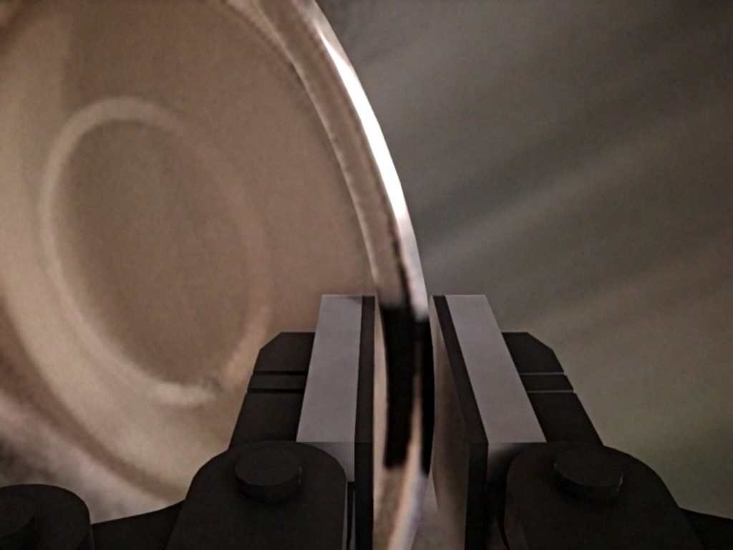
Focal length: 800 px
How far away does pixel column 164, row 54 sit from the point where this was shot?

14.0 cm, roughly.

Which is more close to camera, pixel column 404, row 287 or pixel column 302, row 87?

Closer: pixel column 404, row 287

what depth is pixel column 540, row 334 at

Looks like 22.8 cm.

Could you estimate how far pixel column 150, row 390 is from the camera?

16.7 cm from the camera.

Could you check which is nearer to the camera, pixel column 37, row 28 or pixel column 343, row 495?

Going with pixel column 343, row 495.

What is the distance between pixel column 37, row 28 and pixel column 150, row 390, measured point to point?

7.5 cm

